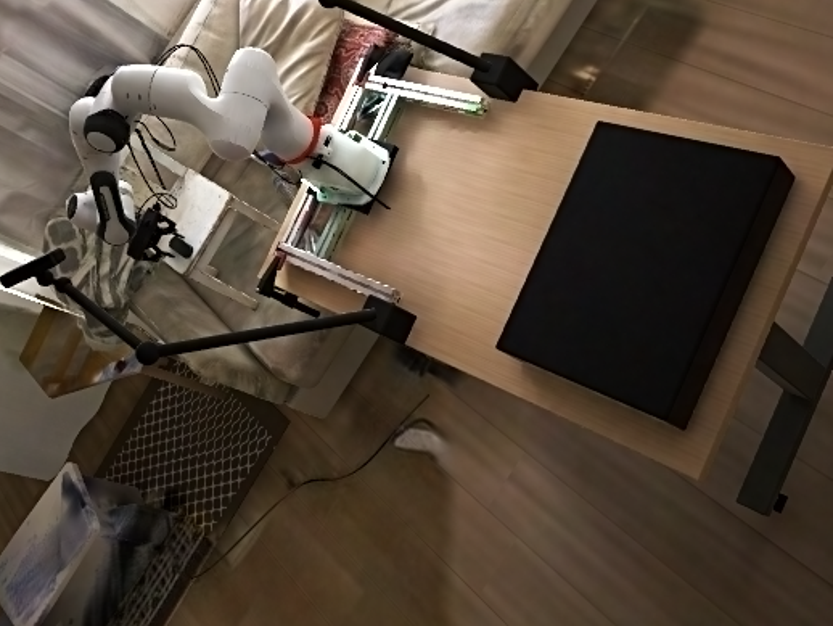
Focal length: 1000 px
Exceeds 0.9 metres in width: the black flat box at 679,219? Return a boolean. -> False
